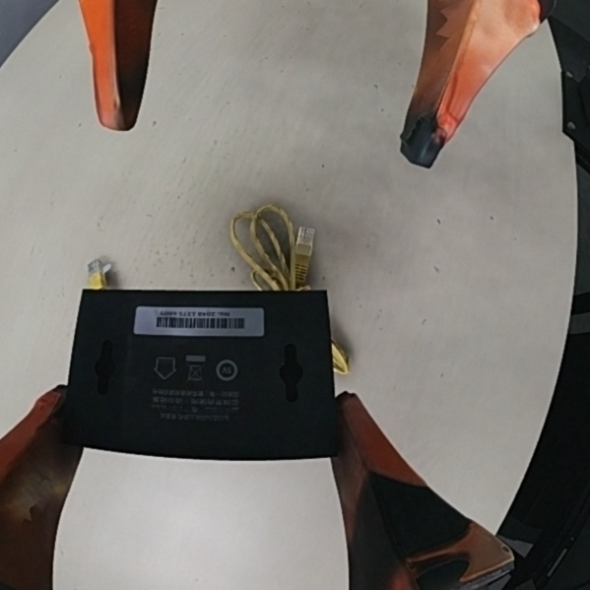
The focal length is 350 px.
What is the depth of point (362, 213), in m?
0.247
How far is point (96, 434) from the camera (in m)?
0.089
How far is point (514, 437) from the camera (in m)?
0.198
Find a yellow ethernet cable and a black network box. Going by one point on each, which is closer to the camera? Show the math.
Yellow ethernet cable: pixel (296, 272), depth ≈ 22.9 cm
Black network box: pixel (280, 401), depth ≈ 9.4 cm
Depths: 9.4 < 22.9
Closer: black network box
